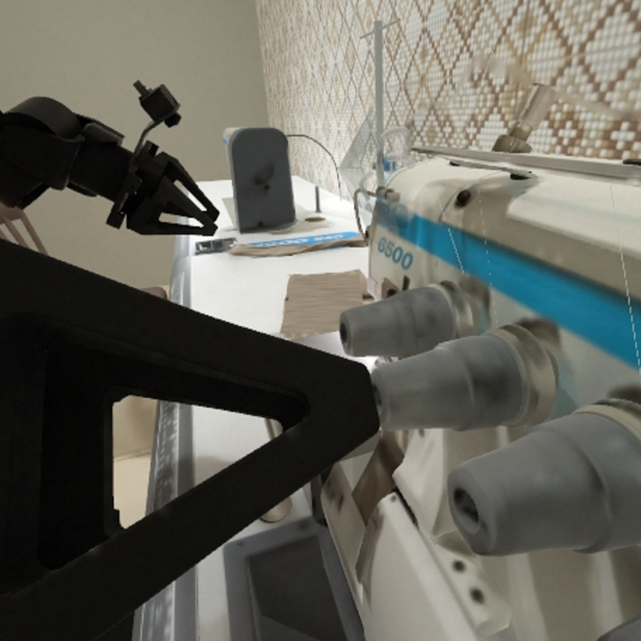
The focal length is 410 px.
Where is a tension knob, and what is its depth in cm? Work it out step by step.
Location: (428, 392)
Edges: (439, 344), (456, 431)
Size in the image = sqrt((456 - 439)^2 + (431 - 344)^2) = 89 px
Physical size: about 2.2 cm
Depth = focal length * physical size / size in the image = 410 * 2.2 / 89 = 10.1 cm
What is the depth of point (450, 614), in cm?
13.0
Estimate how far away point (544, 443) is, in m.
0.074
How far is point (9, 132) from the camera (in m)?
0.360
